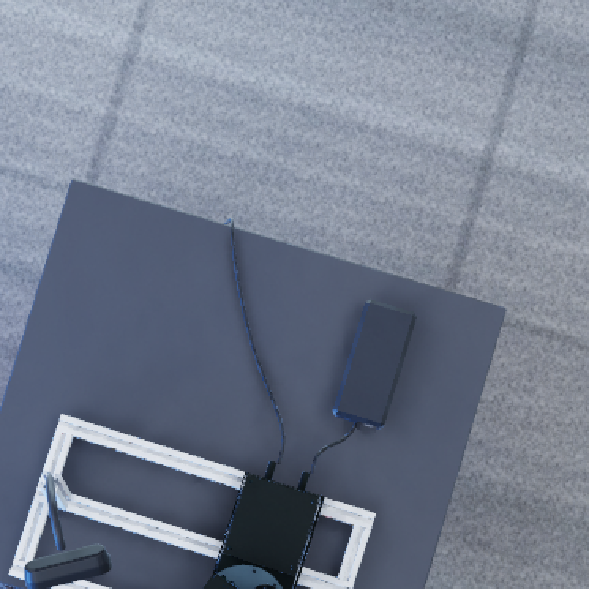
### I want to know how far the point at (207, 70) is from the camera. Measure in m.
5.20

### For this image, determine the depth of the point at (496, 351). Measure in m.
5.16

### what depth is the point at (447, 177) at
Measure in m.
5.19

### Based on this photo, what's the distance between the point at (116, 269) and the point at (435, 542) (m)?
0.49

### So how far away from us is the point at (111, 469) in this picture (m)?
4.48

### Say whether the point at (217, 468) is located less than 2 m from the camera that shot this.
No.

